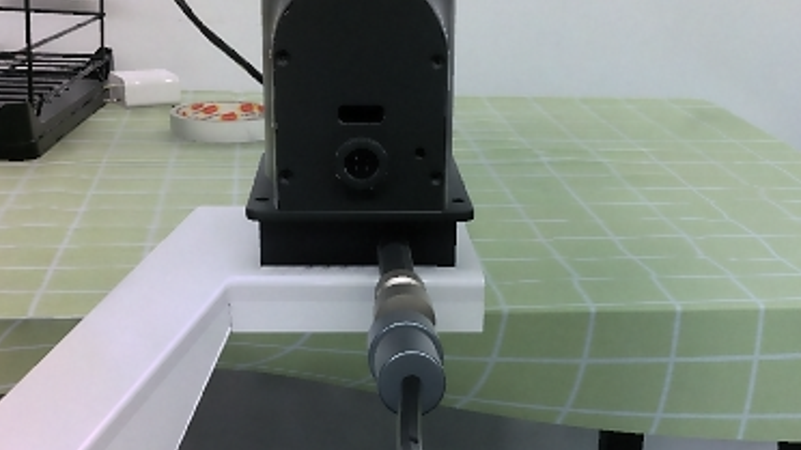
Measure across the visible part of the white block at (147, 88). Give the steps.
True size ≈ 6.3 cm
Edge pixels: (110, 90), (180, 87)
Size in pixels = √((180 − 110)² + (90 − 87)²) = 70 px
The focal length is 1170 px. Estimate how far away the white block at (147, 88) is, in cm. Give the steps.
Depth = focal length × true size ÷ size in pixels = 1170 × 6.3 ÷ 70 = 105.3 cm
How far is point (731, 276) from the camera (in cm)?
68.2
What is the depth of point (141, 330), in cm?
41.1
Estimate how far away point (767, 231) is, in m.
0.773
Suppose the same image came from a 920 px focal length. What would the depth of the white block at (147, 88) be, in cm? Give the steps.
Depth = focal length × true size ÷ size in pixels = 920 × 6.3 ÷ 70 = 82.8 cm
